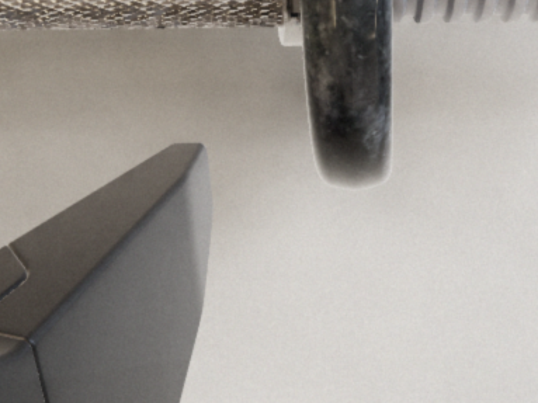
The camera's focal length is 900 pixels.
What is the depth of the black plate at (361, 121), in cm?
14.8
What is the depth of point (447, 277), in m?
0.230
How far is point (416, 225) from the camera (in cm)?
23.1
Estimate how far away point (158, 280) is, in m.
0.089
